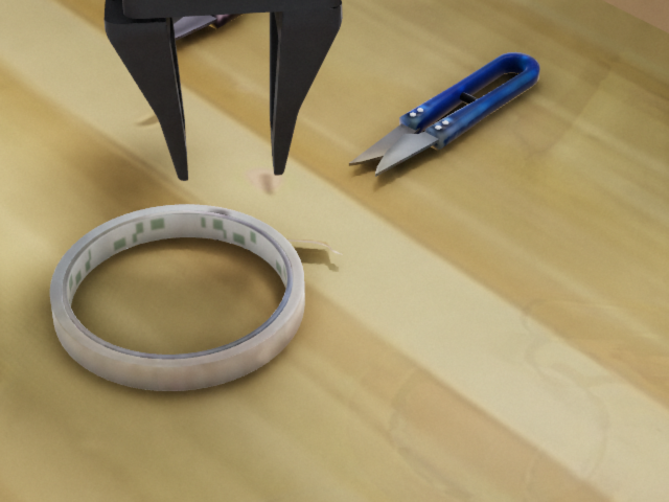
Which object has the greater depth, the blue thread snips at 396,146 or point 444,456?
=> blue thread snips at 396,146
Distance between the white tape roll at 125,231 and the blue thread snips at 396,146 please
(in mm)
=> 118
Depth reading at the white tape roll at 125,231 in mm?
=> 625
Depth to point 628,45, please. (in mm)
=> 743
